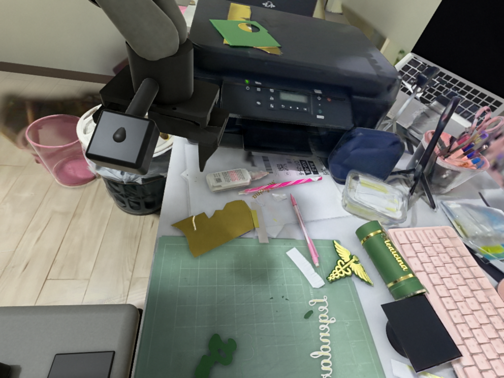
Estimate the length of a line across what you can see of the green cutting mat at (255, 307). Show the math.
Actual size: about 30.0 cm
Edges: (145, 307), (360, 307)
Size in pixels = 360 - 145 = 215 px
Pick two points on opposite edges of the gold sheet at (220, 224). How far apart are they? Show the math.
Actual size: about 11.6 cm
Edges: (187, 239), (249, 211)
Size in pixels = sqrt((249 - 187)^2 + (239 - 211)^2) = 68 px
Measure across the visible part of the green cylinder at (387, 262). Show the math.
Actual size: about 4.5 cm
Edges: (376, 269), (401, 254)
Size in pixels = sqrt((401 - 376)^2 + (269 - 254)^2) = 29 px
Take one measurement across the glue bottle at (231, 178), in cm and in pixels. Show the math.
Actual size: about 8.1 cm
Edges: (207, 183), (249, 175)
Size in pixels = sqrt((249 - 207)^2 + (183 - 175)^2) = 43 px
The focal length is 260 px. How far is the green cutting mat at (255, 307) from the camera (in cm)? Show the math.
Depth = focal length * actual size / size in pixels = 260 * 30.0 / 215 = 36.3 cm
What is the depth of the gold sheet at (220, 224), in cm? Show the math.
Depth = focal length * actual size / size in pixels = 260 * 11.6 / 68 = 44.4 cm
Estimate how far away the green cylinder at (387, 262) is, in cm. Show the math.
Depth = focal length * actual size / size in pixels = 260 * 4.5 / 29 = 40.3 cm
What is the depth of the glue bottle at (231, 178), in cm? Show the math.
Depth = focal length * actual size / size in pixels = 260 * 8.1 / 43 = 49.0 cm
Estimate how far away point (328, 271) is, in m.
0.42
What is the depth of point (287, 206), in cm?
49.1
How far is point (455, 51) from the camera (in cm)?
69.0
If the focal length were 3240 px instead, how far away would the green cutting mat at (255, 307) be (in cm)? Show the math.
Depth = focal length * actual size / size in pixels = 3240 * 30.0 / 215 = 452.1 cm
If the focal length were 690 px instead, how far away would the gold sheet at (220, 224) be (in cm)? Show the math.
Depth = focal length * actual size / size in pixels = 690 * 11.6 / 68 = 117.7 cm
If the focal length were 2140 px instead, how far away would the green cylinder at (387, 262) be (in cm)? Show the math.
Depth = focal length * actual size / size in pixels = 2140 * 4.5 / 29 = 332.1 cm
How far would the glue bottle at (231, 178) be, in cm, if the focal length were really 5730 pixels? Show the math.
Depth = focal length * actual size / size in pixels = 5730 * 8.1 / 43 = 1079.4 cm
